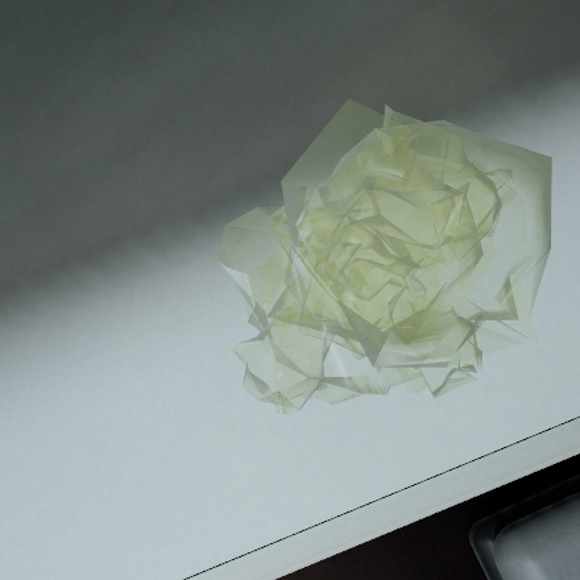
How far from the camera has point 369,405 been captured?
18.8 centimetres

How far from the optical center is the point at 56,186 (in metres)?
0.243

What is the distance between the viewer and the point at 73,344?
0.215 m

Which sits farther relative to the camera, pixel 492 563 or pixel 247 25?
pixel 492 563

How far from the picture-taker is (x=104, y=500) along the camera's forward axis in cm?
19.0

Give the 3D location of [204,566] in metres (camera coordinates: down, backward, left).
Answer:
(0.099, -0.177, 0.030)

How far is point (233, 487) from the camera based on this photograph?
0.185 m

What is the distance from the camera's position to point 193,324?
210 mm

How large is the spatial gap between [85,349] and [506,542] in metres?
0.558

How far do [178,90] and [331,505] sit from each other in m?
0.198

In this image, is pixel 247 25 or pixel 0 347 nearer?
pixel 0 347

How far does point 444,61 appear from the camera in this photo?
23.8cm

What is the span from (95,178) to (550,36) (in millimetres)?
214

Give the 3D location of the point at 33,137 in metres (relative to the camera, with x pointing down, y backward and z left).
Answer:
(-0.070, -0.255, 0.119)

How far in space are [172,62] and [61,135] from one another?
0.205 ft

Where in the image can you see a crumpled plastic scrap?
(433, 215)

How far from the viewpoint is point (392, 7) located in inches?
9.95

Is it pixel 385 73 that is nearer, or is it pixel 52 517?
pixel 52 517
